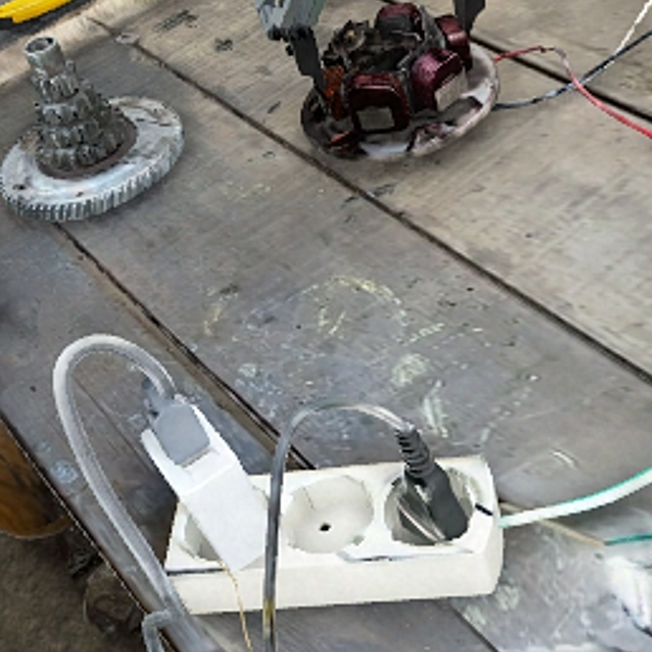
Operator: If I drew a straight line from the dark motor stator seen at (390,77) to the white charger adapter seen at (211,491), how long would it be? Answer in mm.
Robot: 308mm
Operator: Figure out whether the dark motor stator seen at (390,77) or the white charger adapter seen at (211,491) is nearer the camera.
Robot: the white charger adapter
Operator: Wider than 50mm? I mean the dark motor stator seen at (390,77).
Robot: yes
